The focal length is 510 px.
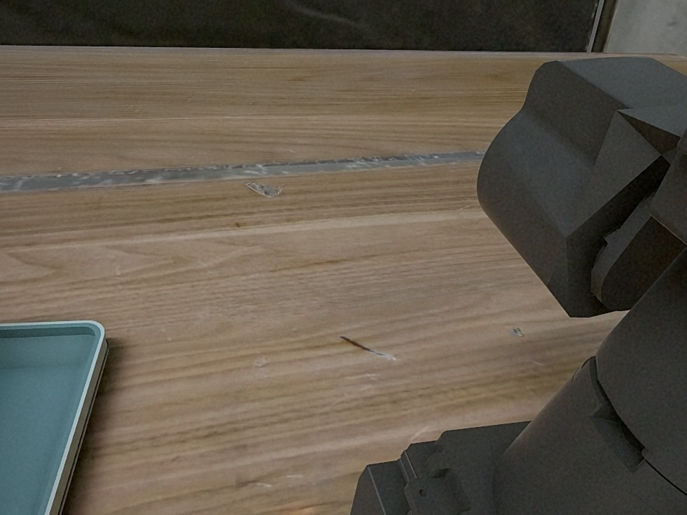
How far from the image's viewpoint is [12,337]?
28.9cm

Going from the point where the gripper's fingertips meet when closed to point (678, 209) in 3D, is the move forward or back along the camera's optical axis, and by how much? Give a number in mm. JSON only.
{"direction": "back", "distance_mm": 47}

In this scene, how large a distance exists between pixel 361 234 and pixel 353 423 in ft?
0.52

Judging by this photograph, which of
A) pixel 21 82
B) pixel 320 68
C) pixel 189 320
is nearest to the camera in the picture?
pixel 189 320

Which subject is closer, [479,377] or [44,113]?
[479,377]

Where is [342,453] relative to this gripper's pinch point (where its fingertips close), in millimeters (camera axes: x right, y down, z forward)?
(-12, 4, 128)

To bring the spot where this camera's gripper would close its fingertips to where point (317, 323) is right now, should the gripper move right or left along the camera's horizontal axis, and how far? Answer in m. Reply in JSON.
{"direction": "left", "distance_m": 0.028}

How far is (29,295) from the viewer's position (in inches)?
13.06

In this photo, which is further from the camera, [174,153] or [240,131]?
[240,131]

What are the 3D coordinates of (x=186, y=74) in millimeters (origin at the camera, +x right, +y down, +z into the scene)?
(-168, -197, 569)

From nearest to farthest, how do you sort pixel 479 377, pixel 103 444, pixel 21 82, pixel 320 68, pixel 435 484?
pixel 435 484 → pixel 103 444 → pixel 479 377 → pixel 21 82 → pixel 320 68

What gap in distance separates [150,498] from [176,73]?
1.501ft

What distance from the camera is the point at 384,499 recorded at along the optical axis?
6.79 inches

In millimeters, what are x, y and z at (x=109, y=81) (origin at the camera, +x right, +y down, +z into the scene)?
(-237, -180, 545)

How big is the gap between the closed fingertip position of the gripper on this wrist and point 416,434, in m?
0.14

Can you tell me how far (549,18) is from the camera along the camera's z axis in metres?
0.72

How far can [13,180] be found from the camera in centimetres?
41.5

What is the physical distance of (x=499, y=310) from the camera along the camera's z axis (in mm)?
341

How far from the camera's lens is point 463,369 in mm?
305

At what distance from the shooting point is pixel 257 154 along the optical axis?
0.46 metres

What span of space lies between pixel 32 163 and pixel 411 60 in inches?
17.04

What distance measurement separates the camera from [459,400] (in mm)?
289

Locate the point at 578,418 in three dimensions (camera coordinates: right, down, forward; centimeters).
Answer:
(6.2, 4.3, 13.2)

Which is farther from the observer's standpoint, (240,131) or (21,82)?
(21,82)

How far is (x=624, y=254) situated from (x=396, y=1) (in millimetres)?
630

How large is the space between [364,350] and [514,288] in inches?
4.82

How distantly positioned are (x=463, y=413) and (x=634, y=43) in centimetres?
83.5
